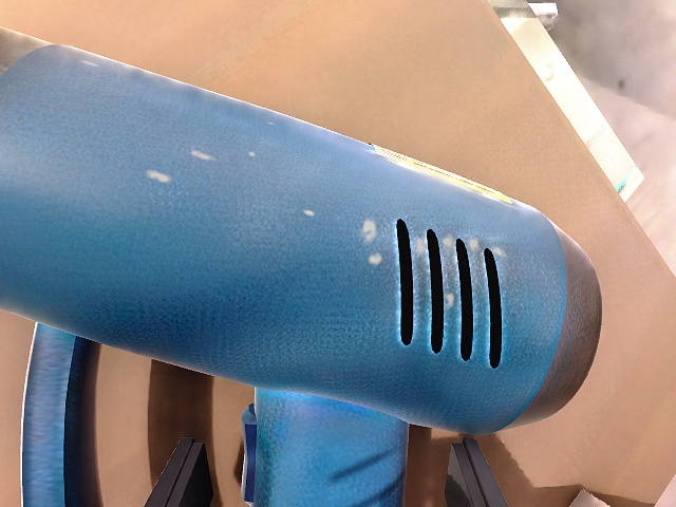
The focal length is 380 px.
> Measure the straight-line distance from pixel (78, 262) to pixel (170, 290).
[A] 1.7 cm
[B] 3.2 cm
A
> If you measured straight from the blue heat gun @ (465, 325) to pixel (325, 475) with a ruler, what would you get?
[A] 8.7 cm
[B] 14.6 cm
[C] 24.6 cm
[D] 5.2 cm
D
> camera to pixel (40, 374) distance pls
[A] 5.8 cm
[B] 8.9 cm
B
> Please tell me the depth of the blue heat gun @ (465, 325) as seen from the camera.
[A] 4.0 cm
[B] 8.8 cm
B
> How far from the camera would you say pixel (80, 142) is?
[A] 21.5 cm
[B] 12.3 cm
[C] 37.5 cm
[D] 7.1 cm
D
